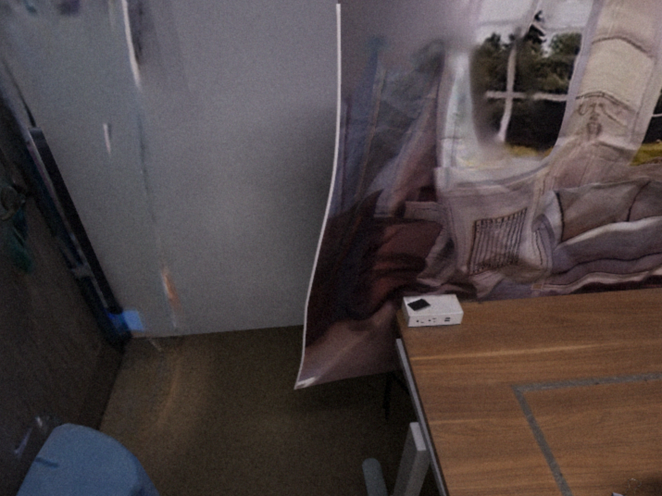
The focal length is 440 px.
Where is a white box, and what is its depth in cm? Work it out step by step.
Location: (421, 313)
Opposite edges: (402, 312), (461, 308)
Apparent size = √((461 - 402)² + (312 - 308)²) = 59 px
Physical size ≈ 14.9 cm
Distance = focal length · physical size / apparent size = 440 · 14.9 / 59 = 111.1 cm
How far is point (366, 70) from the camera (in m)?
0.789
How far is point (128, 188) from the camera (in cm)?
172.7
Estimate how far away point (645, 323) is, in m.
1.132
